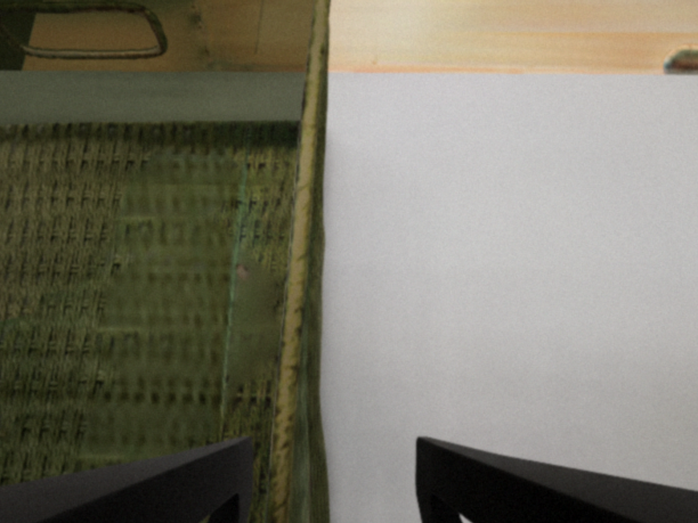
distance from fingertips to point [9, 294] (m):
0.27
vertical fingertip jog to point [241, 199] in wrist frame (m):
up by 0.08
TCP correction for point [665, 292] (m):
right by 0.21, up by 0.02
